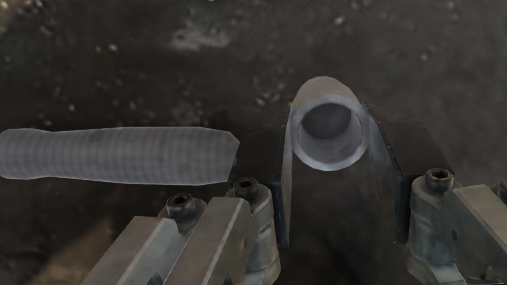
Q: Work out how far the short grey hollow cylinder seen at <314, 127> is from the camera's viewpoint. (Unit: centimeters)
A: Approximately 14.4 centimeters.
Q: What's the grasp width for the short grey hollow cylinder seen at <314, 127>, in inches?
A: I'd put it at 1.0 inches.
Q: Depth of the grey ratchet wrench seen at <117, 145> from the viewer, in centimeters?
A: The camera is 19.3 centimeters from the grey ratchet wrench seen at <117, 145>.
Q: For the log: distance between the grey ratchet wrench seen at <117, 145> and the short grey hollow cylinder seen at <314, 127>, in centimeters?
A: Looks like 11.2 centimeters.
